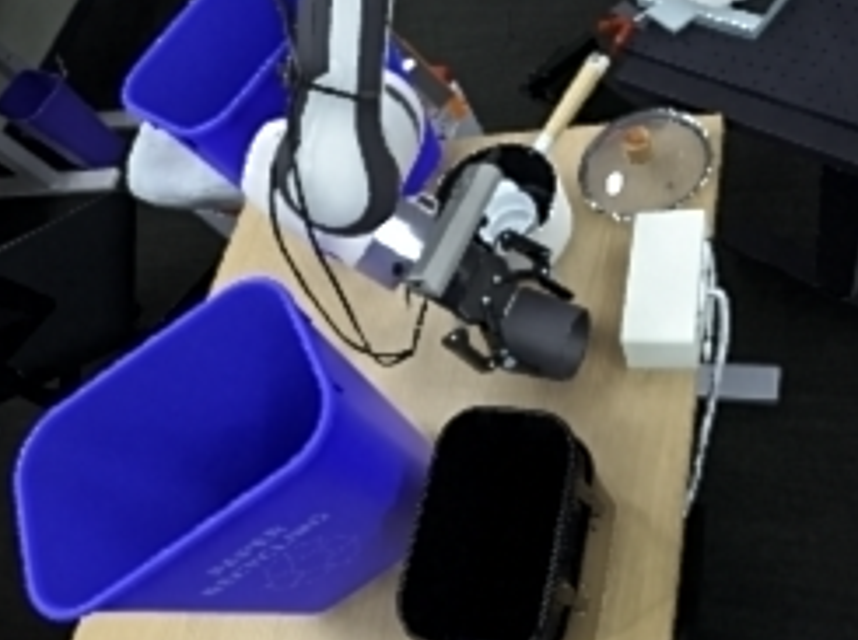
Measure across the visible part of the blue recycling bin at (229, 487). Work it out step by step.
Physical size: about 30.8 cm
Edges: (119, 362), (296, 615)
Size in pixels = sqrt((296 - 119)^2 + (615 - 362)^2) = 309 px
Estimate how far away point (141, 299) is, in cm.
225.7
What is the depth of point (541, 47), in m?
2.130
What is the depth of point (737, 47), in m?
0.930
